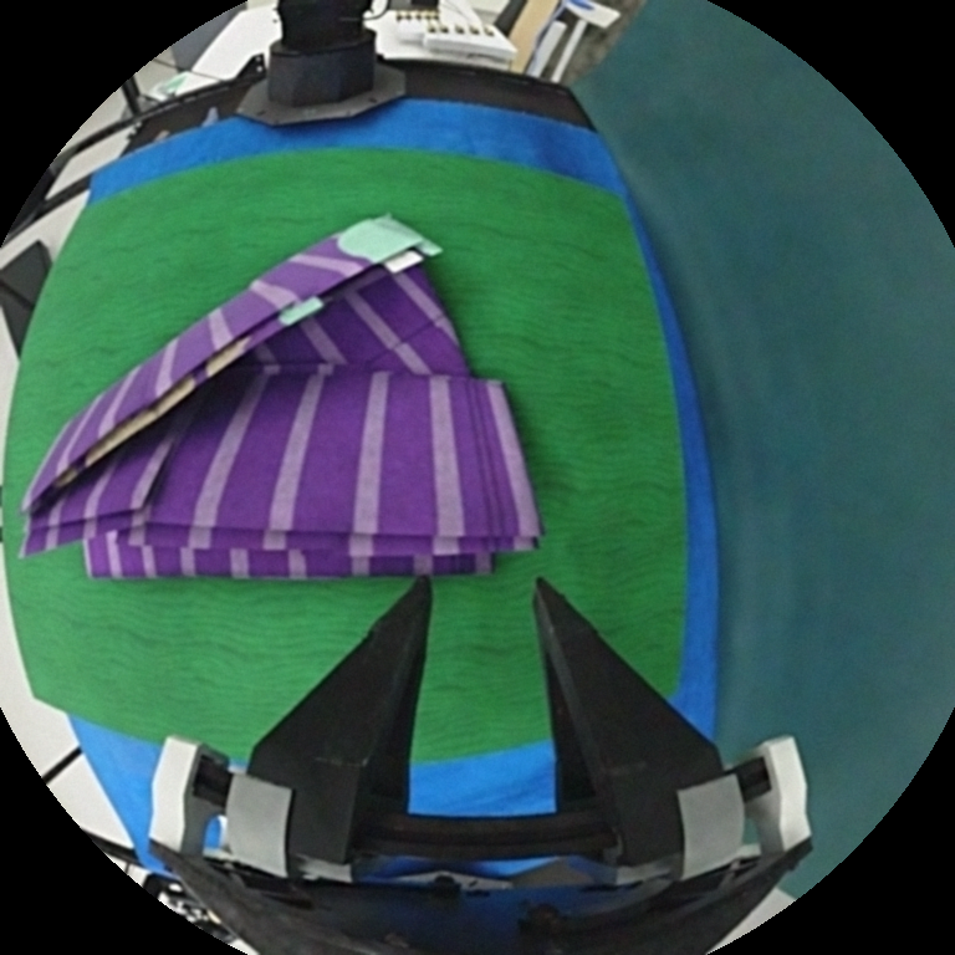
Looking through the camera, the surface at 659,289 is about 13.1 inches away.
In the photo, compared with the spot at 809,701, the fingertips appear higher.
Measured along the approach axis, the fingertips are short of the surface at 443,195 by 7.2 inches.
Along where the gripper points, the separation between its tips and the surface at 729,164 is 11.0 inches.
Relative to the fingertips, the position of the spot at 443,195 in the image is higher.
